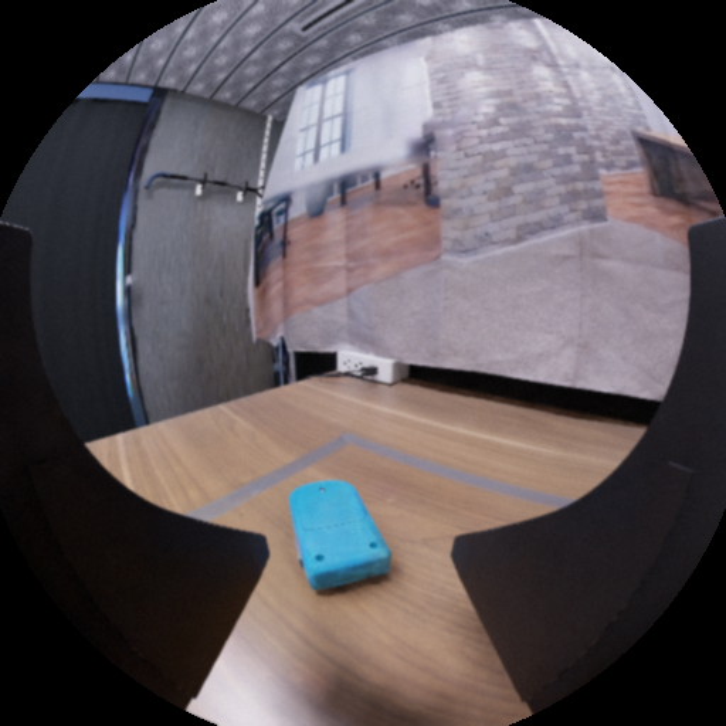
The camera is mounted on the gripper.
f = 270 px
1. The turquoise handheld gadget at (356,546) and pixel (529,365): how much farther off is the second one?
0.233 meters.
2. Length of the straight line joining pixel (518,132) and the turquoise handheld gadget at (356,546)?
0.578 meters.
3. Pixel (156,345) is how far from the camera?
1.136 meters.
4. Check whether the distance from the camera to pixel (400,152) exceeds 0.2 meters.
Yes.
5. What's the camera depth reading for pixel (129,268)?
0.927 meters.
6. depth of pixel (185,322)
1.251 meters.
7. Is pixel (640,365) less than 0.1 meters out from the lens?
No.
8. What is the distance between the camera and pixel (518,132)?
0.280 meters.
